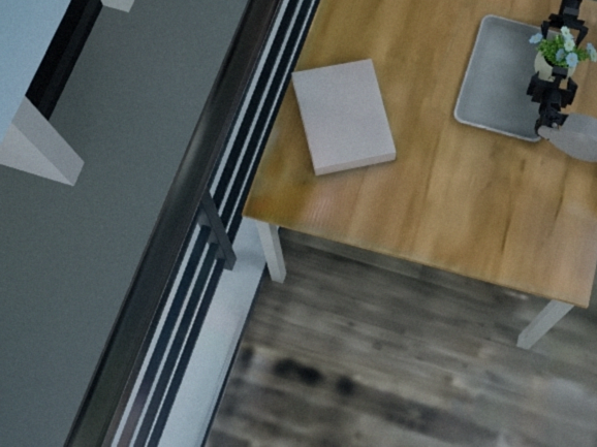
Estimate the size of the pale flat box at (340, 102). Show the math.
True span ≈ 32.6 cm
Edges: (332, 66), (356, 167)
Span in pixels = √((356 − 332)² + (167 − 66)²) = 104 px
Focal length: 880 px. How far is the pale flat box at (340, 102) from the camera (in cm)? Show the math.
Distance = focal length × true span ÷ span in pixels = 880 × 32.6 ÷ 104 = 275.8 cm
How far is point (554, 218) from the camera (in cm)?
254.0
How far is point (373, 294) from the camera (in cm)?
325.3
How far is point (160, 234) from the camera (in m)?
2.292
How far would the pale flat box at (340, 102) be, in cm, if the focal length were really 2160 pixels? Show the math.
Distance = focal length × true span ÷ span in pixels = 2160 × 32.6 ÷ 104 = 677.1 cm
